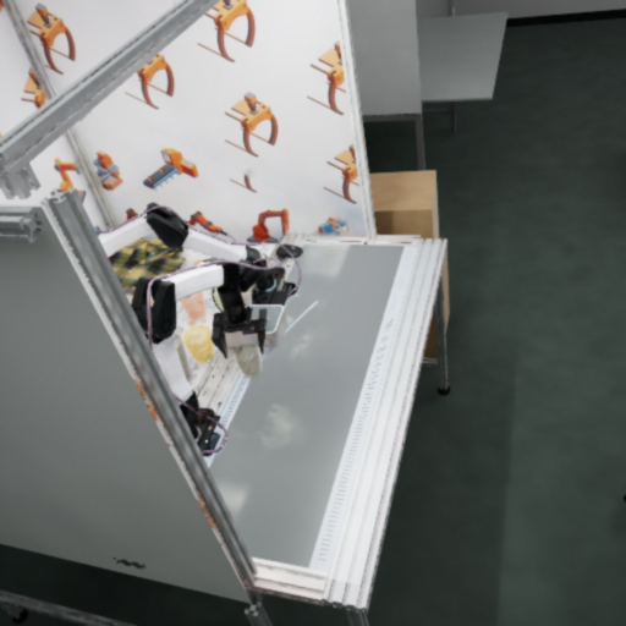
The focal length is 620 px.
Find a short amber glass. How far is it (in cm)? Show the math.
Pixel: (202, 351)
Edges: (192, 326), (209, 361)
Span in pixels = √((209 - 192)² + (361 - 326)²) = 39 px
Physical span ≈ 11.5 cm
Depth = focal length · physical span / span in pixels = 620 · 11.5 / 39 = 182.8 cm
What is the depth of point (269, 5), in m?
1.74
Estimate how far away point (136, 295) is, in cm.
139.3
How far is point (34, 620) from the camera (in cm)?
213.5
